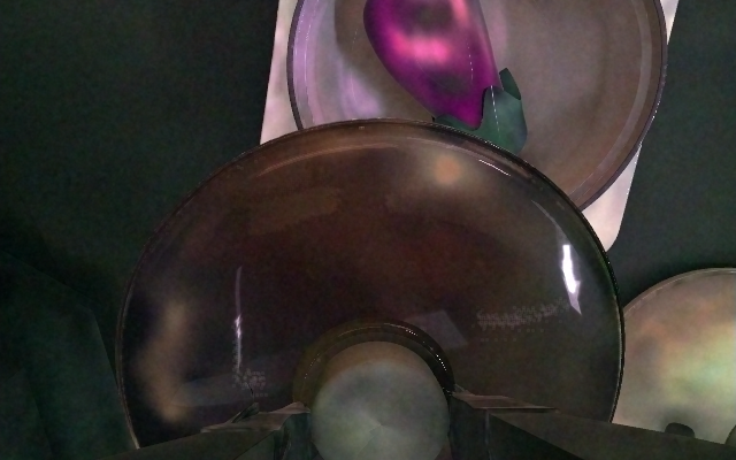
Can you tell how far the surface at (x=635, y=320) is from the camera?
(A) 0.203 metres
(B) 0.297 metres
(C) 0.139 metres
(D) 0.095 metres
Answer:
(B) 0.297 metres
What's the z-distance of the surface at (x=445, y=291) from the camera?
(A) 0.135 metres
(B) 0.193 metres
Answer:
(A) 0.135 metres
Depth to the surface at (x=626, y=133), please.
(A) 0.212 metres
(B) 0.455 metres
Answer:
(A) 0.212 metres
